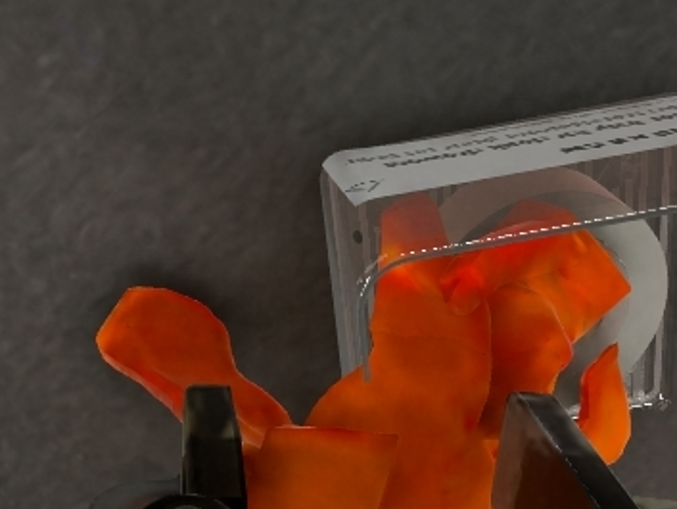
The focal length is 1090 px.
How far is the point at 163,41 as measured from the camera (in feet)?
0.746

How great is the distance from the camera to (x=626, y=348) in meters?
0.250

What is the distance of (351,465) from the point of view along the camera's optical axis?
0.507 feet

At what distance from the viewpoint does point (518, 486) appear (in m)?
0.162

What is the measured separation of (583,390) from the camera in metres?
0.229

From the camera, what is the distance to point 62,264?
24.1 cm

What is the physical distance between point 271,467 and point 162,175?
101 millimetres

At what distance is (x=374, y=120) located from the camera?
0.244 meters

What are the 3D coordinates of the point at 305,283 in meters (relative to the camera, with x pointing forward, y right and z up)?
(0.256, -0.008, -0.007)

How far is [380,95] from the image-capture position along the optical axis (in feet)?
0.795

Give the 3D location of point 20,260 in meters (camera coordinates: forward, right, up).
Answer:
(0.238, -0.071, -0.001)

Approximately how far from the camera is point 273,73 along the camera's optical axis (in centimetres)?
23.5

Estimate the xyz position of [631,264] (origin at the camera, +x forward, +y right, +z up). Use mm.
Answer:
(242, 61, -3)
